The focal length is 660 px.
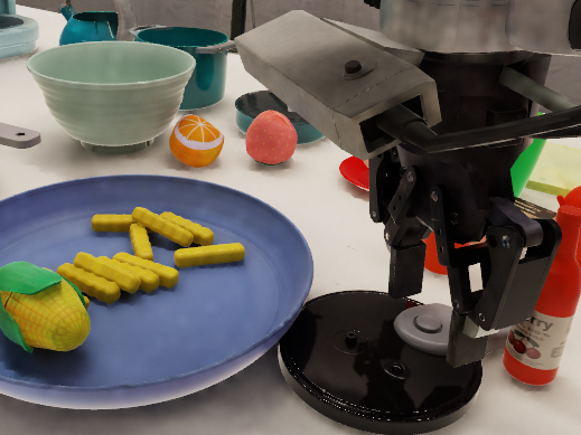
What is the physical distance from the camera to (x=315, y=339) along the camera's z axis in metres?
0.401

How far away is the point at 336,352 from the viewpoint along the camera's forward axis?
0.390 meters

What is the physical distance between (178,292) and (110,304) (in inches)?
1.81

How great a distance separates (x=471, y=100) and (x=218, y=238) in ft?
0.862

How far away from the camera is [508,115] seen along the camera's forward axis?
298mm

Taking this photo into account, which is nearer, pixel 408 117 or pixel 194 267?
pixel 408 117

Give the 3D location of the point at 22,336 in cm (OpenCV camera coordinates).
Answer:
(-15.0, 6.6, 36.5)

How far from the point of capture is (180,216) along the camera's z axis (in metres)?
0.532

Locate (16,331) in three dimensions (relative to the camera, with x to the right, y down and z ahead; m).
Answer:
(-0.154, 0.064, 0.366)

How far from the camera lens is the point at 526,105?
312 mm

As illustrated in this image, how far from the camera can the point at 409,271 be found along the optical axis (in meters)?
0.418

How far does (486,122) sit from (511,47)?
38 millimetres

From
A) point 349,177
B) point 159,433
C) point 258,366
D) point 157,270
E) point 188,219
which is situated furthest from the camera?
point 349,177

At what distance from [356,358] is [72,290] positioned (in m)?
0.171

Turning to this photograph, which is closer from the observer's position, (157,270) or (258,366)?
(258,366)

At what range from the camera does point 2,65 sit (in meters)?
0.917

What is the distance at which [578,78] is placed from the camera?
3.398ft

